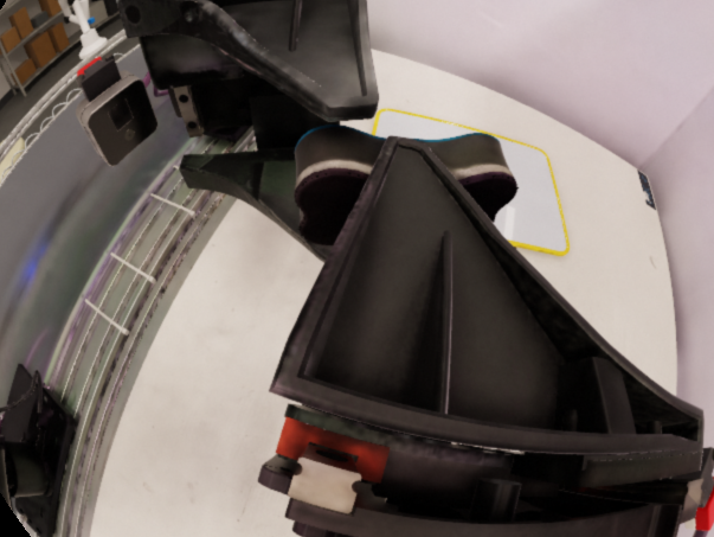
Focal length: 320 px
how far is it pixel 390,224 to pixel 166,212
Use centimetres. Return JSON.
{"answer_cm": 38.5}
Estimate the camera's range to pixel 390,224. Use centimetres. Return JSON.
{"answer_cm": 7.5}
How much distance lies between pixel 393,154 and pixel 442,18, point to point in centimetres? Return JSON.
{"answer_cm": 63.9}
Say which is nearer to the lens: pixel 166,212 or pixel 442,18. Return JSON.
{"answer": "pixel 166,212"}
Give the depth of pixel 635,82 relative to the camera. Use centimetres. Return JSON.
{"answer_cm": 39.3}
